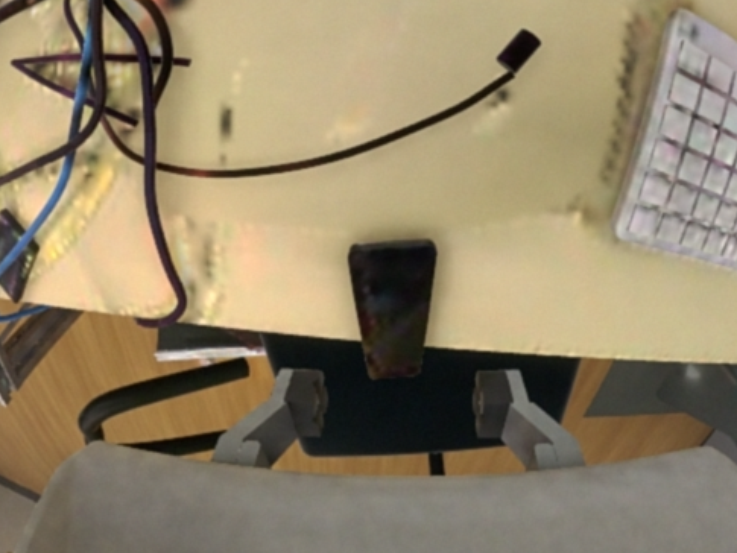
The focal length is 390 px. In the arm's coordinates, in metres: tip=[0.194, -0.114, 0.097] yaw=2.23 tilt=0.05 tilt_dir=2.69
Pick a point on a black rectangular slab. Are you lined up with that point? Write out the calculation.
Black rectangular slab: pixel (403, 293)
Spot straight below the gripper: (397, 293)
Gap right in the image ≈ 0.003 m
Gap up in the image ≈ -0.001 m
Image right, in the arm's axes = (cos(yaw), sin(yaw)) = (cos(2.23), sin(2.23)) = (-0.612, 0.790)
Image up, in the arm's axes = (-sin(yaw), cos(yaw)) = (-0.790, -0.612)
Move = gap right × image right + gap up × image up = 0.003 × (-0.612, 0.790) + (-0.001) × (-0.790, -0.612) = (-0.001, 0.003) m
New position = tip + move = (0.194, -0.114) + (-0.001, 0.003) = (0.193, -0.111) m
Length of the move = √((-0.001)² + 0.003²) = 0.003 m
Lined up (within 0.02 m)? 0.003 < 0.02, so yes
